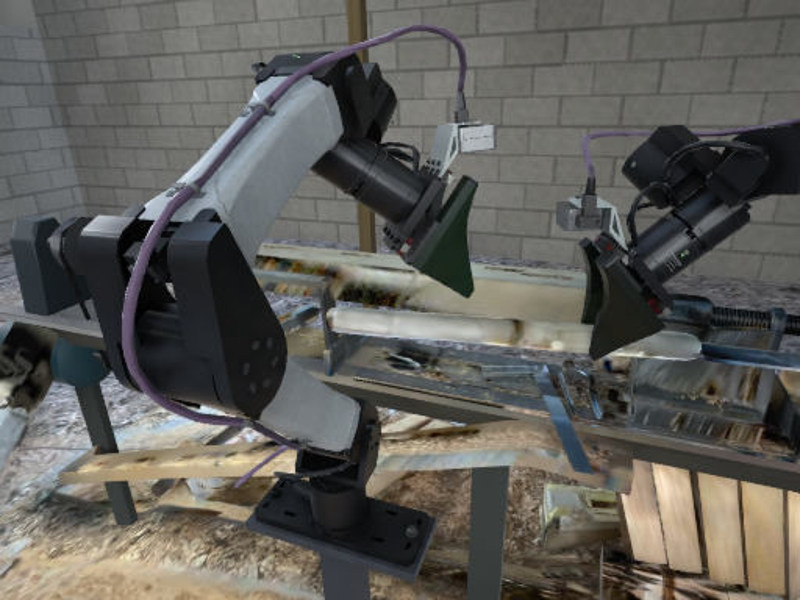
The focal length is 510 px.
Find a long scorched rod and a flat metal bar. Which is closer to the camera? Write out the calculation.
Long scorched rod: pixel (492, 335), depth ≈ 56.7 cm
Flat metal bar: pixel (546, 383), depth ≈ 85.9 cm
Compare the depths: 56.7 < 85.9
Closer: long scorched rod
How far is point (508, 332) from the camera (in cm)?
56.6
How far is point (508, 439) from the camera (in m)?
0.799
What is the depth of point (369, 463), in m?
0.545
